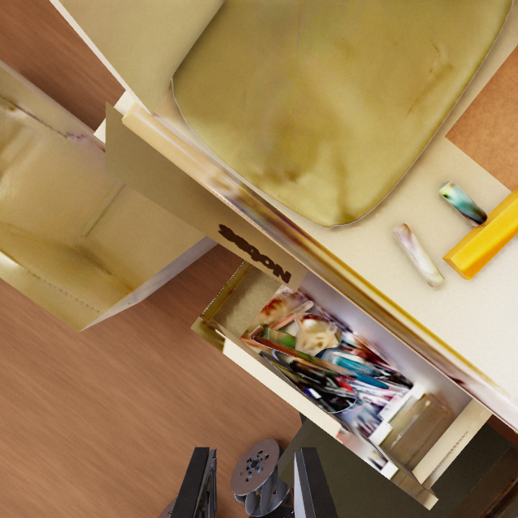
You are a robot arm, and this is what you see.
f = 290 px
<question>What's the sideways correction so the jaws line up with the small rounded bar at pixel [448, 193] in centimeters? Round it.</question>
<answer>Right 12 centimetres</answer>
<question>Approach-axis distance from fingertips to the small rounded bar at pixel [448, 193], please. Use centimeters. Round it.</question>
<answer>Approx. 7 centimetres</answer>
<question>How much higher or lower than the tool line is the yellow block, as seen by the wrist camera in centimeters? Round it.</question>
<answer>Up 10 centimetres</answer>
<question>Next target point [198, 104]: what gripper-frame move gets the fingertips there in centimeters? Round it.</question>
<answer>Left 4 centimetres, up 19 centimetres, forward 7 centimetres</answer>
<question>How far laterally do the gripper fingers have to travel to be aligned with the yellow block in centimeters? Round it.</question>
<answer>Right 15 centimetres</answer>
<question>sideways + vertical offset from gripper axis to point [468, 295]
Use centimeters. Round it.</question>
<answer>Right 15 centimetres, up 7 centimetres</answer>
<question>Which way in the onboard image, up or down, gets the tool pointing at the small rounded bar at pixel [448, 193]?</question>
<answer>Up</answer>
